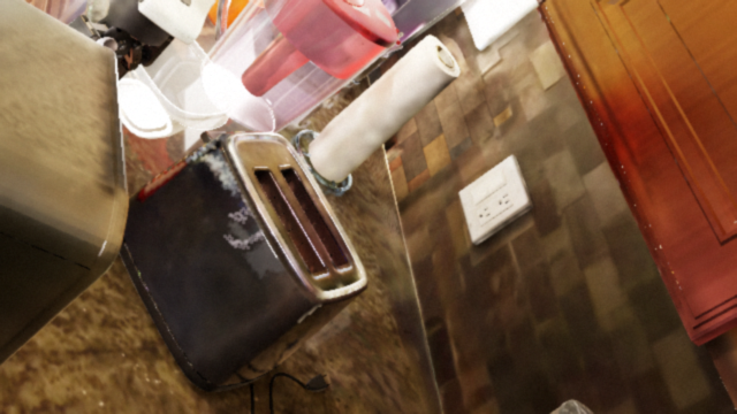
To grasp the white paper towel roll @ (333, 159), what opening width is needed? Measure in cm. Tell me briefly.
Best guess: 8.1 centimetres.
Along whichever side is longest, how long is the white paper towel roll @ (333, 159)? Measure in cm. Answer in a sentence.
I'd say 29.0 centimetres.
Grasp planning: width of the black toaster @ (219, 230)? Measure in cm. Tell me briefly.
The black toaster @ (219, 230): about 23.8 centimetres.
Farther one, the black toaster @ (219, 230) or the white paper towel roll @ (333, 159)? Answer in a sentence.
The white paper towel roll is further.
